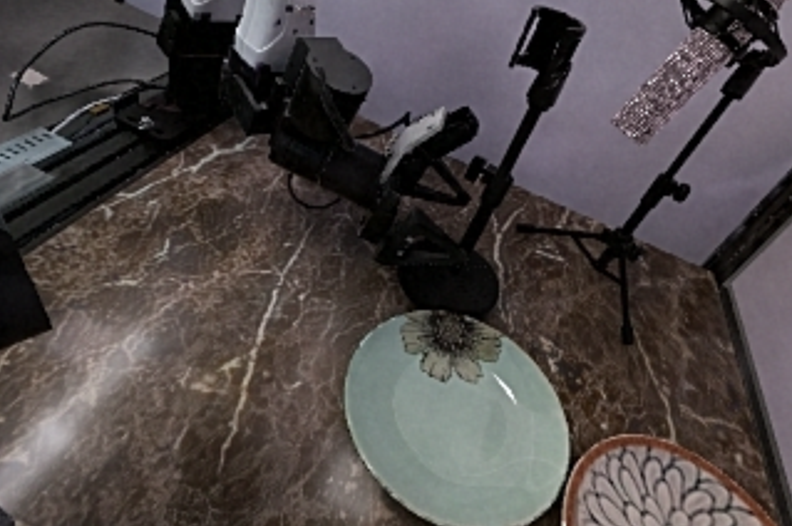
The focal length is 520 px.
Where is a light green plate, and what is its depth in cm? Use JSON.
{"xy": [458, 385], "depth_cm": 46.6}
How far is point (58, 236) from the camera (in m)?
0.465
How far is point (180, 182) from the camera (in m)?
0.564
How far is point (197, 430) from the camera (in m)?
0.377
